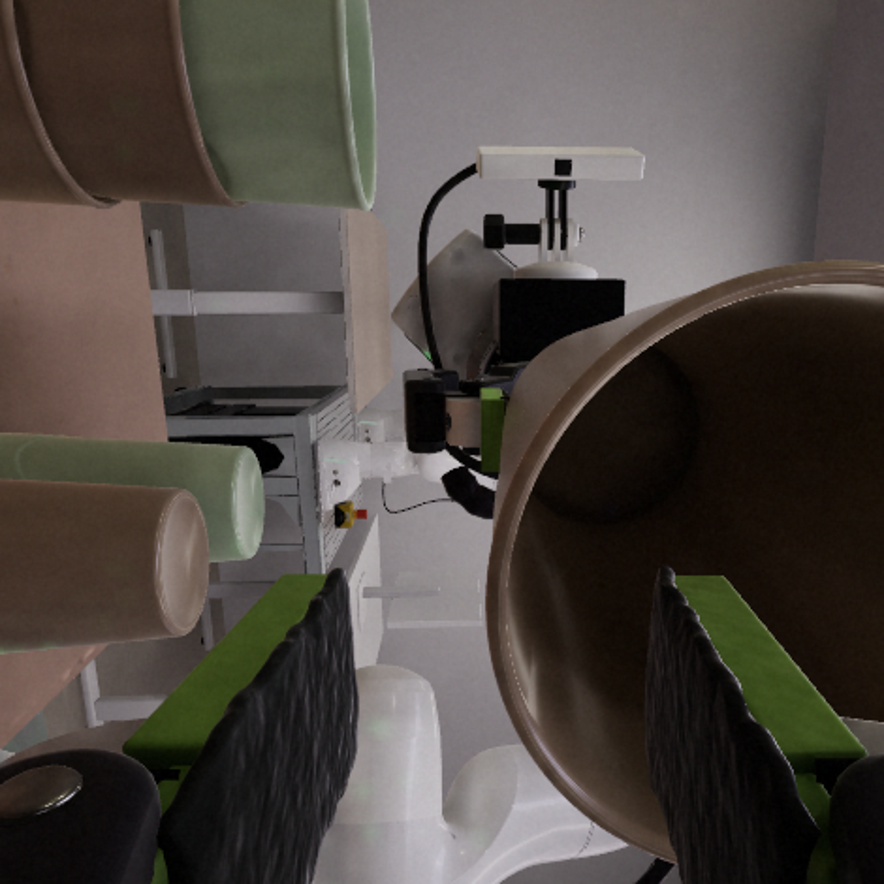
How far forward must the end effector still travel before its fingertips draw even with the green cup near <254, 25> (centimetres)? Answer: 17.0 centimetres
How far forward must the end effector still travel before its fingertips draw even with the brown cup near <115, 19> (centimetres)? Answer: 16.6 centimetres
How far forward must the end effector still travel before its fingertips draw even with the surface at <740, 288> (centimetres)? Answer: 1.4 centimetres
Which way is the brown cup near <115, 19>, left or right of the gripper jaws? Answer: Left
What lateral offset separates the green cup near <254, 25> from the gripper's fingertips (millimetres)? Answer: Left: 74 millimetres
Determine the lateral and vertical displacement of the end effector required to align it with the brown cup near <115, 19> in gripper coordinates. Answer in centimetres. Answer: Left: 11.3 centimetres; up: 12.3 centimetres
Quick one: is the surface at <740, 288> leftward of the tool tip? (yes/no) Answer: No
